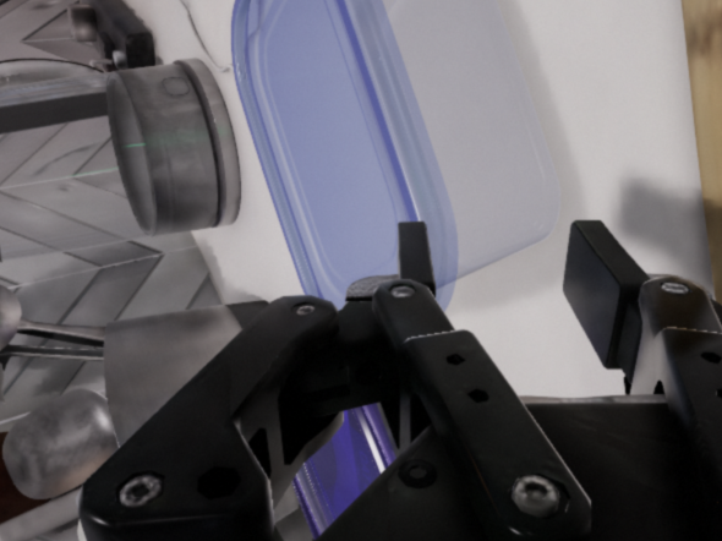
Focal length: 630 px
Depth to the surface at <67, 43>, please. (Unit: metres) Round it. About 0.95 m
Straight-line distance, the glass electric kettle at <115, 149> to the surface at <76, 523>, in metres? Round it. About 0.31 m
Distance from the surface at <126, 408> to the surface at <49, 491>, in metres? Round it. About 0.12 m
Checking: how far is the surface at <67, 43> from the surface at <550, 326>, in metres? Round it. About 0.93 m
